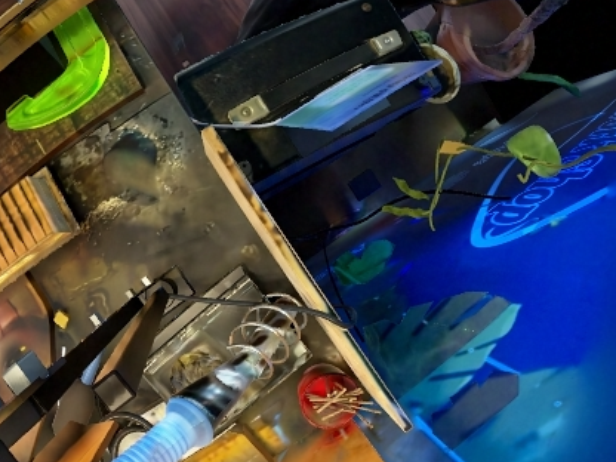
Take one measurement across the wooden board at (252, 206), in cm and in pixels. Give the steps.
True span ≈ 14.0 cm
Opposite edges: (202, 130), (323, 312)
Span in pixels = √((323 − 202)² + (312 − 130)²) = 219 px
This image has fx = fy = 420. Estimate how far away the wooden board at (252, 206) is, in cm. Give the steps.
Distance = focal length × true span ÷ span in pixels = 420 × 14.0 ÷ 219 = 26.8 cm
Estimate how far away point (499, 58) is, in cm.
75.8
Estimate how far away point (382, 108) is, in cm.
51.3
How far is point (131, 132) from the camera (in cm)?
30.3
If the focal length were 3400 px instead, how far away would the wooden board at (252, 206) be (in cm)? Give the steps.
Distance = focal length × true span ÷ span in pixels = 3400 × 14.0 ÷ 219 = 217.4 cm
